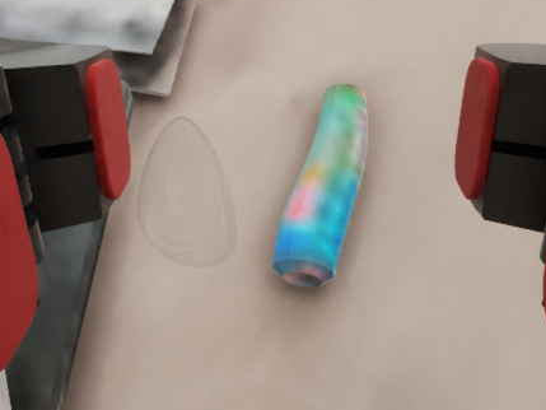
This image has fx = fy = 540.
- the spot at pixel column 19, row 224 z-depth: 9 cm
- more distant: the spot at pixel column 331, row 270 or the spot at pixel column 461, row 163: the spot at pixel column 331, row 270
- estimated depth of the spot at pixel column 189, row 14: 26 cm
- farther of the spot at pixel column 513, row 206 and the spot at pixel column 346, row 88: the spot at pixel column 346, row 88
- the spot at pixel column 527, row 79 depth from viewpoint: 12 cm
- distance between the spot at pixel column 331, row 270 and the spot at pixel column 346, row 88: 8 cm
